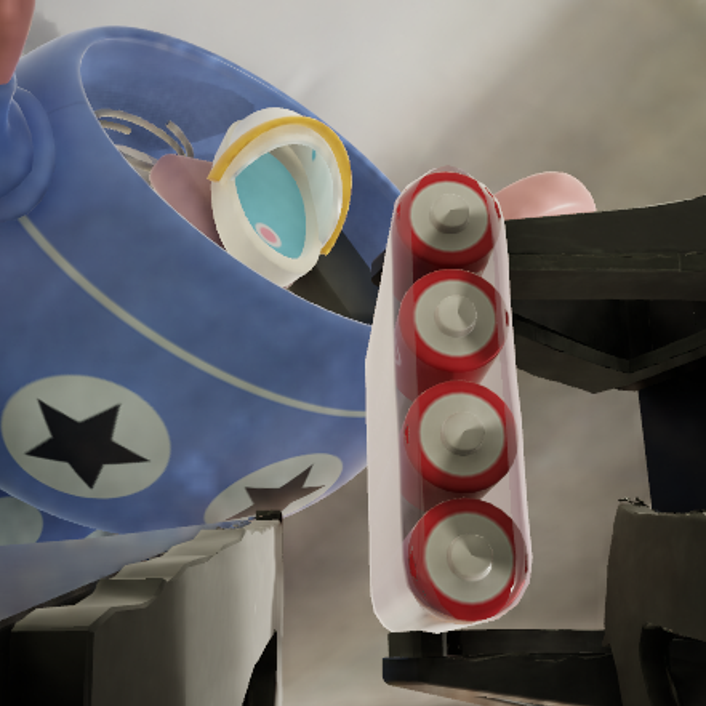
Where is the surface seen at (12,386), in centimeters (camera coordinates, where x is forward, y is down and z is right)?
(19.8, 0.7, -7.6)

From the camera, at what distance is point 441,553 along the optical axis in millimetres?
75

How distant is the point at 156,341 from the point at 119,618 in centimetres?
17.0

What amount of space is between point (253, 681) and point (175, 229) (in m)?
0.13

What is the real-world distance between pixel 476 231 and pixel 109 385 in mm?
131

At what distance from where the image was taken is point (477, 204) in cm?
8.7

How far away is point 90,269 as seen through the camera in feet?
0.62

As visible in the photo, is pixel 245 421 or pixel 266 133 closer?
pixel 245 421

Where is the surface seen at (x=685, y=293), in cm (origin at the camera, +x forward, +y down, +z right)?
(11.7, -0.8, 4.3)

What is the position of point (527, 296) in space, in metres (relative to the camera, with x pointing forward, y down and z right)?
(0.117, -0.007, 0.023)

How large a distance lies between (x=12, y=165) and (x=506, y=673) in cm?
14.6

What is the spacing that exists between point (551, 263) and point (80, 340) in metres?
0.12

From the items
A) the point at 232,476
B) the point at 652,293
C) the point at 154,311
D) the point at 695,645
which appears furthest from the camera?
the point at 232,476

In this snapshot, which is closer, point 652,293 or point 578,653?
point 578,653

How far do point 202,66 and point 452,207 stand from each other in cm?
21.5

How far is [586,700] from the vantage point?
0.09 m

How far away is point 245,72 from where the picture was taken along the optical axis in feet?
0.93

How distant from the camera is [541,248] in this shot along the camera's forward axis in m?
0.11

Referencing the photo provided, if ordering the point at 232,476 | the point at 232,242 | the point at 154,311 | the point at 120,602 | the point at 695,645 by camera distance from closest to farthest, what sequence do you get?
the point at 120,602 → the point at 695,645 → the point at 154,311 → the point at 232,476 → the point at 232,242

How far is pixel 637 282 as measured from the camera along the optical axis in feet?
0.37

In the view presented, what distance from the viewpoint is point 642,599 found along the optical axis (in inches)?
3.18

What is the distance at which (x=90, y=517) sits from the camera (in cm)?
23.0
